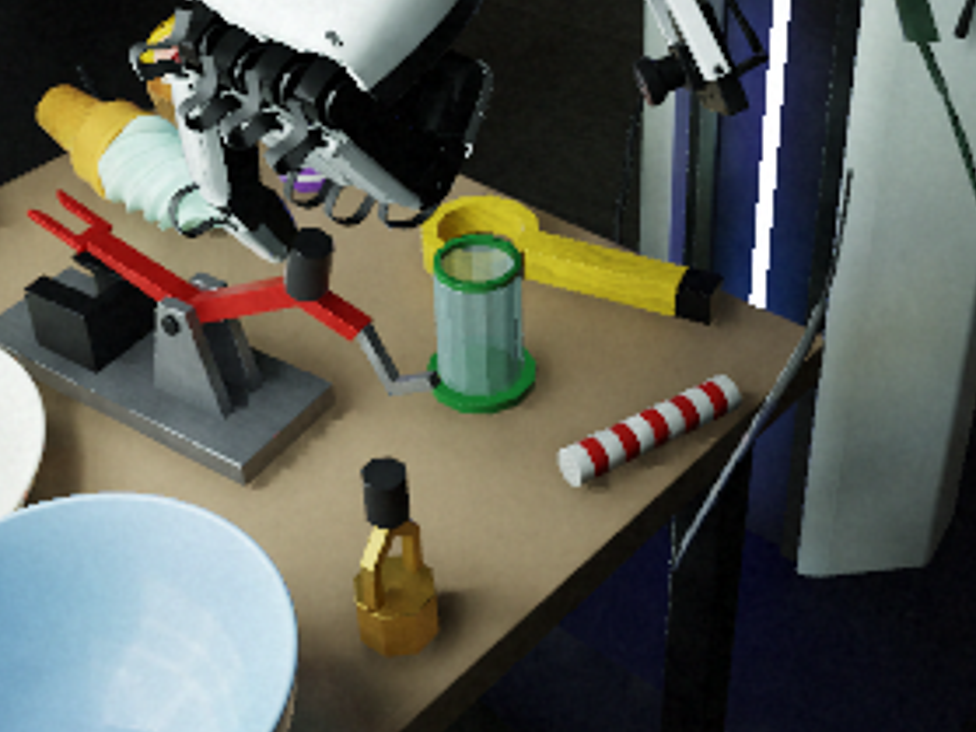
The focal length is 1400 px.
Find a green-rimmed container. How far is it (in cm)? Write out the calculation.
Location: (484, 362)
Edge pixels: (481, 234), (481, 413)
Size in pixels = 413 - 234 = 179 px
Real size: about 8.0 cm
Depth = focal length * real size / size in pixels = 1400 * 8.0 / 179 = 62.6 cm
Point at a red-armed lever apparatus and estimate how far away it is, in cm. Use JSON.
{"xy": [106, 362], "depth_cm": 66.2}
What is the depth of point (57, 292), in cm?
65.8
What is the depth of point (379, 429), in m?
0.633
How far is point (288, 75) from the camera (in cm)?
43.0
